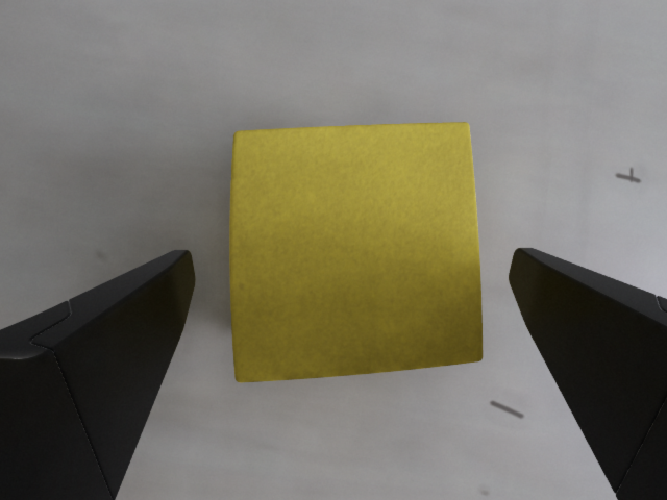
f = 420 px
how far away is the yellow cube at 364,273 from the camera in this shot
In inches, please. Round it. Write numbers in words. Four inches
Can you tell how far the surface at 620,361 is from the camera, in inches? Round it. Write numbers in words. Three inches
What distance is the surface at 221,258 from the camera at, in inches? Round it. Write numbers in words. Six inches
